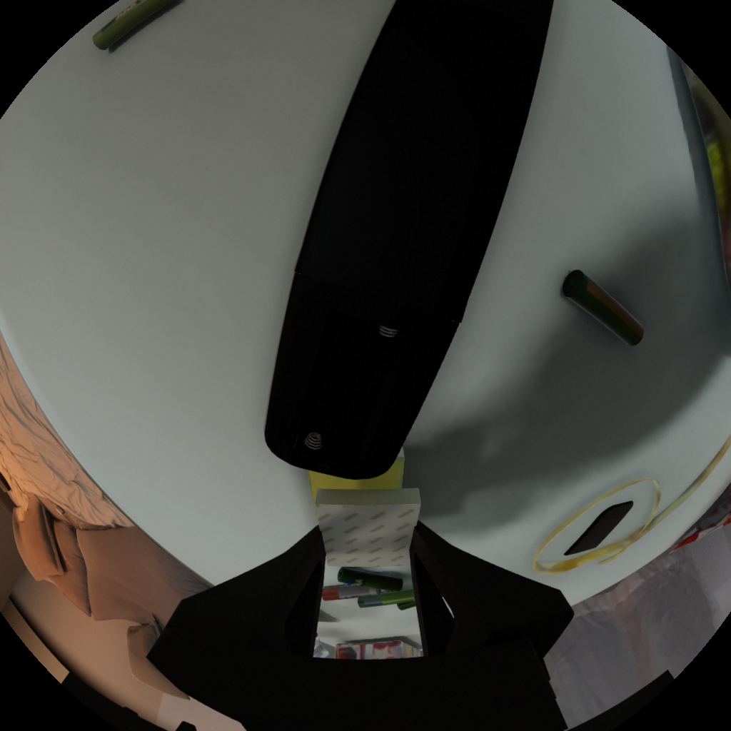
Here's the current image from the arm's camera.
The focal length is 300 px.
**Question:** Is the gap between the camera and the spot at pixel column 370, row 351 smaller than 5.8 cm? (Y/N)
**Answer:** N.

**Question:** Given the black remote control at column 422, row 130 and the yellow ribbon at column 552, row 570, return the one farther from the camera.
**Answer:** The yellow ribbon.

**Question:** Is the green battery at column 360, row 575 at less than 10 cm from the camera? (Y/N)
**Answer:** N.

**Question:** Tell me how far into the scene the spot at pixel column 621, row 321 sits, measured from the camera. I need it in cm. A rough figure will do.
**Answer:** About 8 cm.

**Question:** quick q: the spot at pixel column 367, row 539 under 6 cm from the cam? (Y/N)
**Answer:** N.

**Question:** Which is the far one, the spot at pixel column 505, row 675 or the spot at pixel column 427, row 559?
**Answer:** The spot at pixel column 427, row 559.

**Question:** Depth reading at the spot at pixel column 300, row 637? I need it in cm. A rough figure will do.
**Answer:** About 7 cm.

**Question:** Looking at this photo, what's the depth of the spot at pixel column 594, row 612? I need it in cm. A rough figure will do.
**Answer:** About 40 cm.

